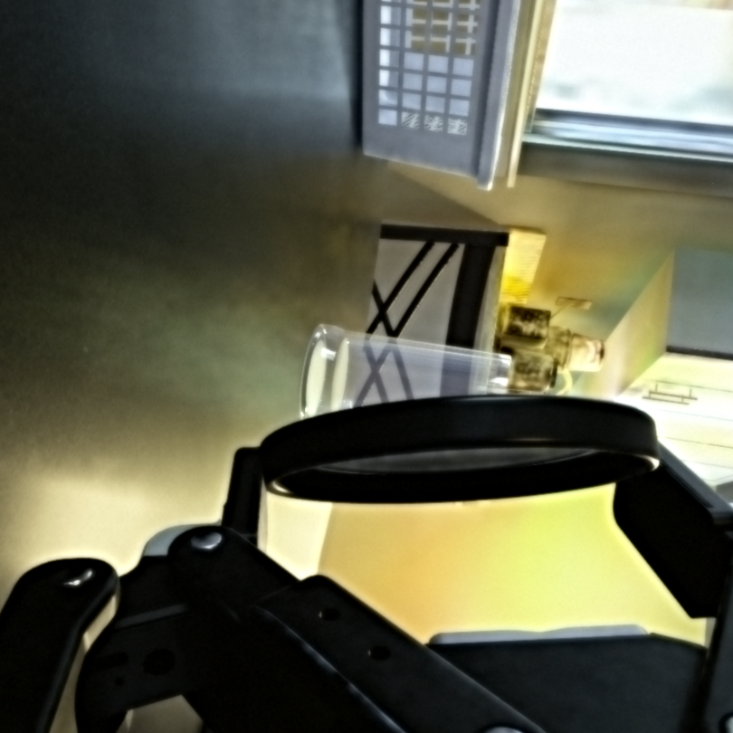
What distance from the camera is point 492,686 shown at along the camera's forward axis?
0.089 metres

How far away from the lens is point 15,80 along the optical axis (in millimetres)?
196

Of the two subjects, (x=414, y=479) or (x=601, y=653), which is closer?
(x=601, y=653)

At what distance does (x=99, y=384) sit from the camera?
0.860ft

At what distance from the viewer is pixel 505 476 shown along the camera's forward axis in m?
0.190

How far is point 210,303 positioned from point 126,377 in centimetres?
8.5

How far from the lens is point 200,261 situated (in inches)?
13.30

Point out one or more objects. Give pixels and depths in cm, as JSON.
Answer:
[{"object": "black round lid", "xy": [580, 434], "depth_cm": 12.1}, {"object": "chair", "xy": [474, 268], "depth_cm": 128.6}, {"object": "white container", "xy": [441, 119], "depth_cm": 70.8}]

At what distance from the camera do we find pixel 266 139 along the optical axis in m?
0.405

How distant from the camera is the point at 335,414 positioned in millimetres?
126

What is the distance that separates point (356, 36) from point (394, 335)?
2.607ft

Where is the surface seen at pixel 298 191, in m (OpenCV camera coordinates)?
(-0.044, -0.114, 0.483)

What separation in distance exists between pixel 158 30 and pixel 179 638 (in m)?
0.232

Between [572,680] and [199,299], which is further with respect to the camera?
[199,299]

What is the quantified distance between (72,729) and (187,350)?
0.847ft

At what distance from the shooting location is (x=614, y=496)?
0.168 metres

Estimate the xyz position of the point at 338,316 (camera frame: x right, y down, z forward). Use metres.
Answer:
(-0.025, -0.046, 0.681)

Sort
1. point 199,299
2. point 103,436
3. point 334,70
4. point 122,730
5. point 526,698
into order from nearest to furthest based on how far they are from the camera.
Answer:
point 526,698 → point 122,730 → point 103,436 → point 199,299 → point 334,70
